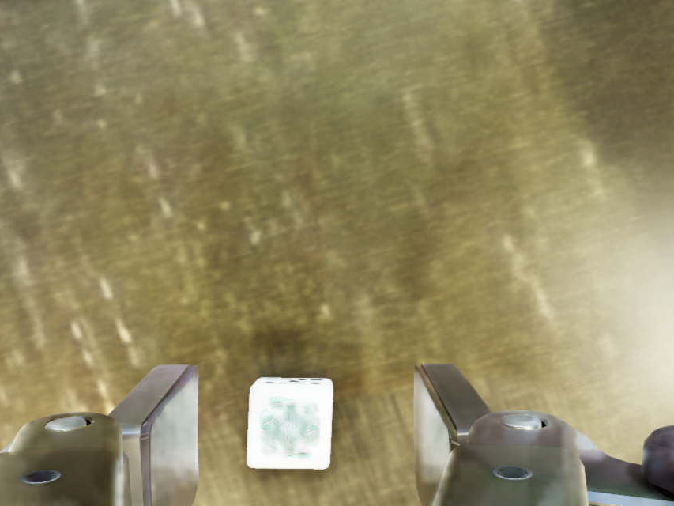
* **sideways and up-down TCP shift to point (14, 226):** 6 cm left and 3 cm up.
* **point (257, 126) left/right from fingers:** 1 cm left.
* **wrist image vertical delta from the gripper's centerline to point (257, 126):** 5 cm up.
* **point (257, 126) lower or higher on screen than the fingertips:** Higher.
